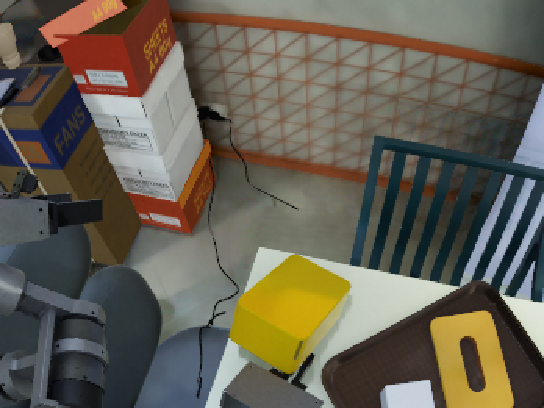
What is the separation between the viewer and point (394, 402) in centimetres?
77.8

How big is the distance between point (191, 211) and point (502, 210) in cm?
117.4

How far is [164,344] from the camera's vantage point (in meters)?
1.218

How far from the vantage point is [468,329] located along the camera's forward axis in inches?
35.12

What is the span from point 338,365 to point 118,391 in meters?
0.493

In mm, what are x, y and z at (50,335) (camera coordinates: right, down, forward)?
(-236, 140, 473)

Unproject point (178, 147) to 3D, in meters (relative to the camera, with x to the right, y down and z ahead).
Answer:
(-0.321, -0.197, 1.666)

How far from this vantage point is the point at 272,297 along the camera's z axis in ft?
2.682

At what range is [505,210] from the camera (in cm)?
115.9

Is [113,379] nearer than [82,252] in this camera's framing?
No

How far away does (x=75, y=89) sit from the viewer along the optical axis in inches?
54.11

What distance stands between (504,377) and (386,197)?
1.836 feet

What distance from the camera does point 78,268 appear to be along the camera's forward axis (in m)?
0.856

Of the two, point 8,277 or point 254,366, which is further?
point 254,366

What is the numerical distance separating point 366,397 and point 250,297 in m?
0.293

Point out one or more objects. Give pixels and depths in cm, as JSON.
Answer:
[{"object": "yellow tissue box", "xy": [302, 302], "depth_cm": 82.4}, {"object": "salmon carton lid", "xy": [88, 13], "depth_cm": 117.8}, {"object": "red paper carton", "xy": [138, 55], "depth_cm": 128.7}, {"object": "brown tray", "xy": [343, 375], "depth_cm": 87.0}, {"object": "white paper carton", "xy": [168, 88], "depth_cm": 151.0}]

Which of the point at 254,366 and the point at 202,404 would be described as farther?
the point at 202,404

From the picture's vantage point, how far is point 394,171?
1188 mm
